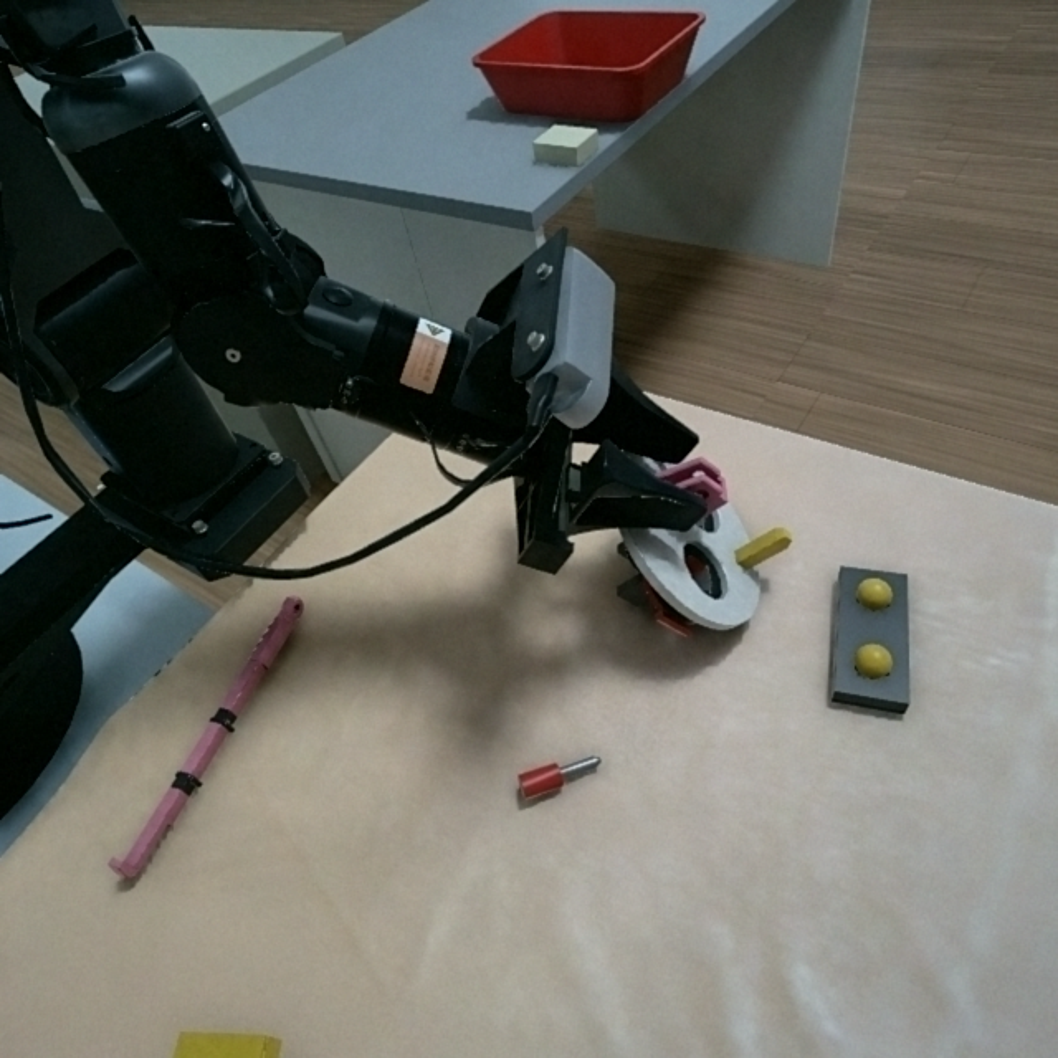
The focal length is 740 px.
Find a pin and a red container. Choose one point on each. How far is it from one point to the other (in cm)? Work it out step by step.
Pin: pixel (554, 776), depth ≈ 38.1 cm
Red container: pixel (584, 75), depth ≈ 90.5 cm
Difference in the image plane ≈ 68.4 cm
Depth difference = 90.5 - 38.1 = 52.4 cm
Straight-line distance = √(difference in the image plane² + depth difference²) = √(68.4² + 52.4²) = 86.2 cm
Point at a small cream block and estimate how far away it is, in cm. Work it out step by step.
Pixel: (577, 149)
Edges: (532, 142), (598, 149)
Apparent size = √((598 - 532)² + (149 - 142)²) = 66 px
Real size ≈ 8.0 cm
Depth = focal length × real size / apparent size = 740 × 8.0 / 66 = 89.7 cm
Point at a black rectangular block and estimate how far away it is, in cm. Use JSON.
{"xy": [891, 696], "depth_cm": 38.0}
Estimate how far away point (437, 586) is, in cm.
49.2
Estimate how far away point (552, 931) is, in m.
0.345
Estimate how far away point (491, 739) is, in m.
0.414
